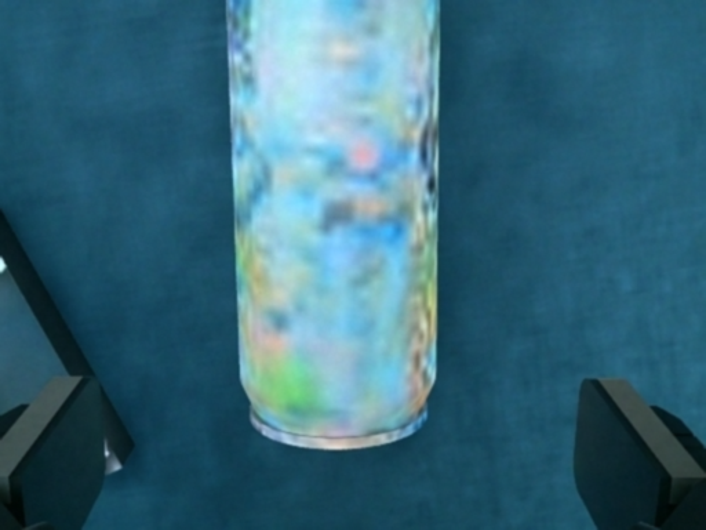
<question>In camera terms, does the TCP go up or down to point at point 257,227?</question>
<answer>up</answer>
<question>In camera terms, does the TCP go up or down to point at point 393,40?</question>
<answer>up</answer>
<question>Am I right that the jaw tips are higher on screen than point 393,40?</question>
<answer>no</answer>
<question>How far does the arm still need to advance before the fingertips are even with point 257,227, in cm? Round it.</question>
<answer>6</answer>
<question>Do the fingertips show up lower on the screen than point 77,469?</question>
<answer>no</answer>
